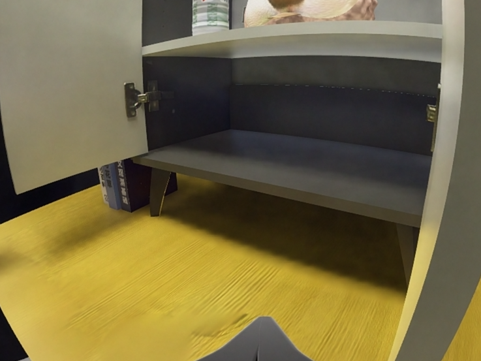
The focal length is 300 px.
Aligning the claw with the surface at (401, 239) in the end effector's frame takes 15.6 cm right and 5.9 cm down.
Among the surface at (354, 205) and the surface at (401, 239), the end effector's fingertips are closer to the surface at (354, 205).
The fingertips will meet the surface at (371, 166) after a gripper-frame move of 15.2 cm right, 2.0 cm up and 38.5 cm forward.
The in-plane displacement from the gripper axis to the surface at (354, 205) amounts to 9.0 cm right and 1.4 cm down.
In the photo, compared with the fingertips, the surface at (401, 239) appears higher.
